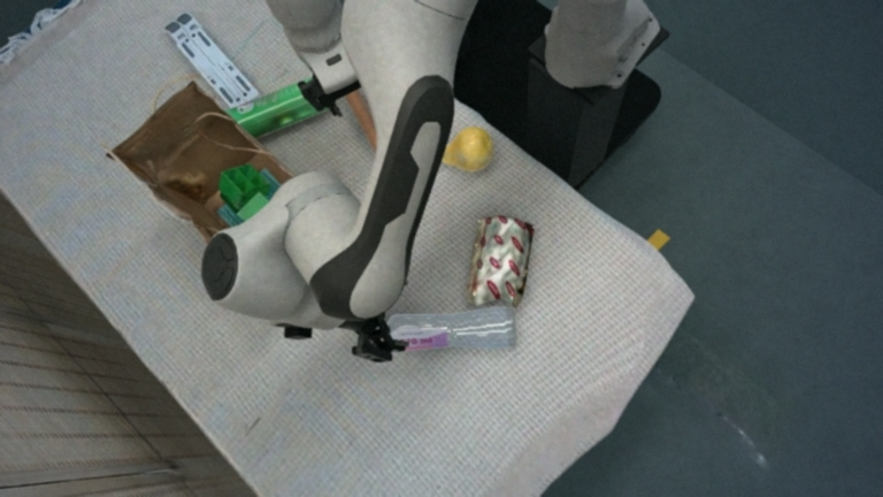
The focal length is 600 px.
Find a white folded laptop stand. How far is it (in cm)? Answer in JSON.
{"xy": [225, 66], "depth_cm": 120.9}
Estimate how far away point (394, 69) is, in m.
0.508
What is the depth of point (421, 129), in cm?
52.3
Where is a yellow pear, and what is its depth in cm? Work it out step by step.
Position in the image: (471, 154)
Edges: (463, 169), (477, 127)
Apparent span = √((477 − 463)² + (169 − 127)²) = 44 px
True span ≈ 7.6 cm
Distance = focal length × true span / apparent span = 600 × 7.6 / 44 = 103.6 cm
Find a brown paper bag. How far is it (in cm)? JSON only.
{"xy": [198, 157], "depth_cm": 106.1}
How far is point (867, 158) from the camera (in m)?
1.750
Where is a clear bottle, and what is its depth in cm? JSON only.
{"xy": [490, 328], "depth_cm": 94.0}
